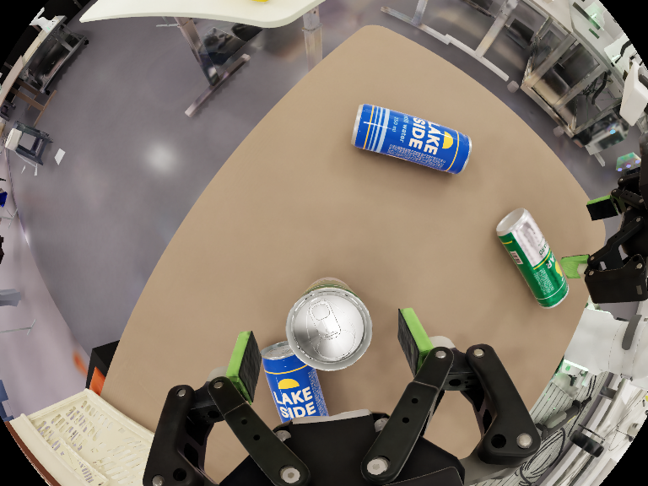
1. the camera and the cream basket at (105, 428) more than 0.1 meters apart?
Yep.
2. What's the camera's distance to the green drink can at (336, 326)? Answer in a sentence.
The green drink can at (336, 326) lies at roughly 0.146 meters from the camera.
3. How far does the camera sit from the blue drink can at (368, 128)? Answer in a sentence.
The camera is separated from the blue drink can at (368, 128) by 0.243 meters.
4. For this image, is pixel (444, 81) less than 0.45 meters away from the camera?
Yep.
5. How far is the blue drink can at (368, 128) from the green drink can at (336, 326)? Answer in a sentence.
Taking depth into account, the blue drink can at (368, 128) and the green drink can at (336, 326) are 0.199 meters apart.
